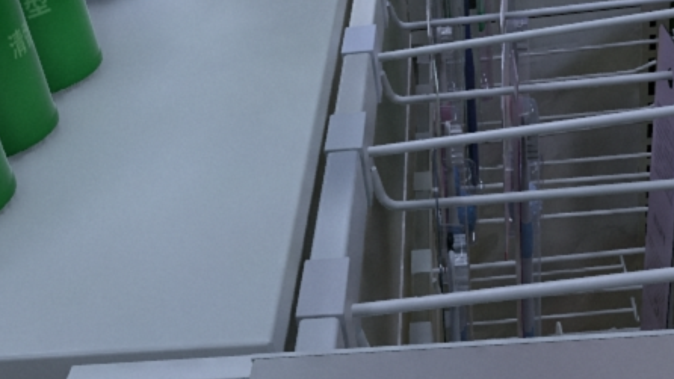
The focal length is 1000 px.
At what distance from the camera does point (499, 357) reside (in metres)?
0.287

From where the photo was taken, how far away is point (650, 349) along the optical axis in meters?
0.280

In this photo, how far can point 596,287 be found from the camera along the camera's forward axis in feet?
1.118

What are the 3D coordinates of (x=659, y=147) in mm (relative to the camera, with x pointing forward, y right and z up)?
(563, 181, 24)

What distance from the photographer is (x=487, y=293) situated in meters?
0.346

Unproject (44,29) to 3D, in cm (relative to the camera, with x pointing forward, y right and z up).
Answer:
(46.6, -13.6, 7.5)

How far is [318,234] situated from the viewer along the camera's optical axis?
0.379 meters

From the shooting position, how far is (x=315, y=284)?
1.150ft

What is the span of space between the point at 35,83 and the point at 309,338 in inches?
7.36

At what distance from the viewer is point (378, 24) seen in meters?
0.566

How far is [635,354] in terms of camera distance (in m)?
0.279

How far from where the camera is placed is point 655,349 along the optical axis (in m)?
0.280

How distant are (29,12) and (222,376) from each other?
0.771 feet

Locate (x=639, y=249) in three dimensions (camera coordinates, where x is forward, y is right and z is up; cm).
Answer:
(82.9, 25.1, -5.0)

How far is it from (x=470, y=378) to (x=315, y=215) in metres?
0.167

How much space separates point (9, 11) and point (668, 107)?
0.280m
